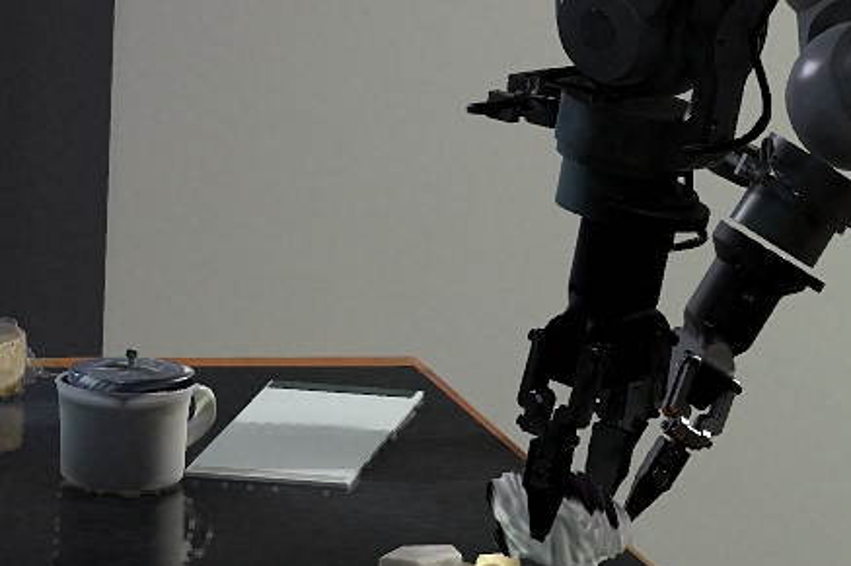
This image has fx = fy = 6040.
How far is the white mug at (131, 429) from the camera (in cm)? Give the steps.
True size ≈ 5.9 cm
Edges: (127, 489), (135, 392)
Apparent size = √((135 − 127)² + (489 − 392)²) = 97 px
Distance from the camera = focal length × true size ÷ apparent size = 6040 × 5.9 ÷ 97 = 367.4 cm
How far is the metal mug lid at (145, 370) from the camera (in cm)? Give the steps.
True size ≈ 7.4 cm
Edges: (68, 370), (192, 370)
Apparent size = 192 − 68 = 124 px
Distance from the camera = focal length × true size ÷ apparent size = 6040 × 7.4 ÷ 124 = 360.5 cm
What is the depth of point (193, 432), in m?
3.606
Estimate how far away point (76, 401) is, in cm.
353.8
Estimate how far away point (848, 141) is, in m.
3.789
